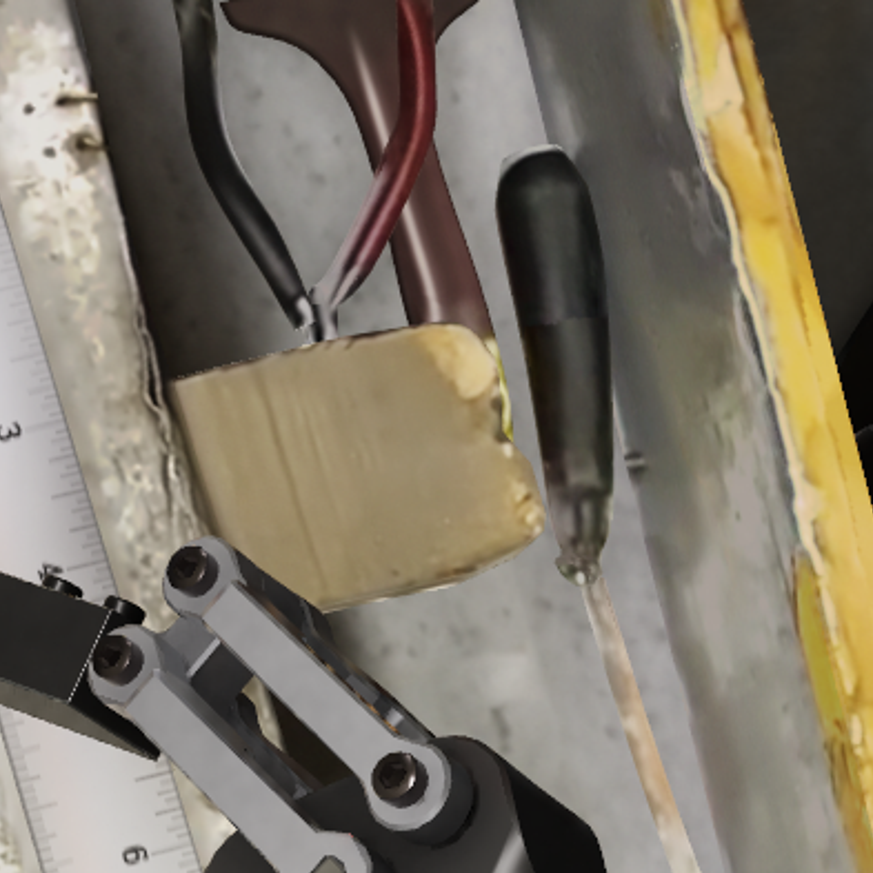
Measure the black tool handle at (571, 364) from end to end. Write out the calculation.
Actual span ≈ 9.5 cm
Endpoints: (533, 146), (603, 548)
Apparent span = √((603 − 533)² + (548 − 146)²) = 408 px
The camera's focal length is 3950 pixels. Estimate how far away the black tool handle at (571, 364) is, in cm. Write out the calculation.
Distance from the camera = focal length × actual span / apparent span = 3950 × 9.5 / 408 = 92.0 cm
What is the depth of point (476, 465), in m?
0.714
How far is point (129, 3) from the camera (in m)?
0.937
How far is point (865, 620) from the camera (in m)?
0.838
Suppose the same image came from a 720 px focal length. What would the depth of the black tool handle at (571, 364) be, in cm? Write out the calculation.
Distance from the camera = focal length × actual span / apparent span = 720 × 9.5 / 408 = 16.8 cm
